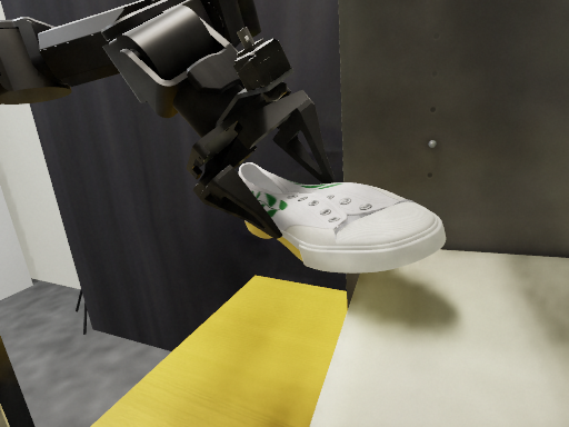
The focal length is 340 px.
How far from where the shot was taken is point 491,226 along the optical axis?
0.333 meters

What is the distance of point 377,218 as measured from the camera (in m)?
0.233

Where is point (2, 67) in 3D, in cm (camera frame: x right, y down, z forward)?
(-43.8, -22.7, 53.0)

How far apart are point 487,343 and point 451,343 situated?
2.2cm

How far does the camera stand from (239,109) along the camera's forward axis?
27.4 centimetres

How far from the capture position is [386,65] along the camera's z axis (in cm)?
32.2

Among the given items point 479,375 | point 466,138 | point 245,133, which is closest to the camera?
point 479,375

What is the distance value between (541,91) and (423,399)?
26.9cm

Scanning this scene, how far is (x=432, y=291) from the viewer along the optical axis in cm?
27.8

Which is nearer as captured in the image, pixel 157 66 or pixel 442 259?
pixel 157 66

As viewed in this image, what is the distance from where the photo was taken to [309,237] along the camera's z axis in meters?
0.260

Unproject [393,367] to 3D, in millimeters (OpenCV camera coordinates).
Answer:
(65, 92, 203)

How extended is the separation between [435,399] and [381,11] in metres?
0.310

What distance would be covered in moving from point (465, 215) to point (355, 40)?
20.1cm

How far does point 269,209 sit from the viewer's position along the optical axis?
1.010ft

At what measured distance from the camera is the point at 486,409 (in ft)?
0.563

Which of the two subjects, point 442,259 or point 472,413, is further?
point 442,259
